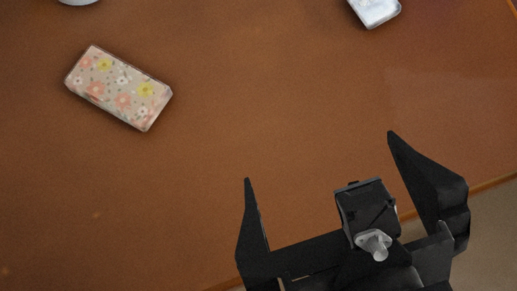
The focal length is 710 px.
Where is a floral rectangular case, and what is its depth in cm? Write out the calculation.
Location: (122, 91)
Edges: (76, 63), (160, 112)
Size in the image = √((160 − 76)² + (112 − 63)²) = 97 px
Actual size ≈ 10.9 cm
Distance from the camera = focal length × actual size ÷ size in the image = 710 × 10.9 ÷ 97 = 79.8 cm
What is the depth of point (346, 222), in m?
0.348
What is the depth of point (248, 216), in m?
0.445
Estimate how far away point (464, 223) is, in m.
0.447
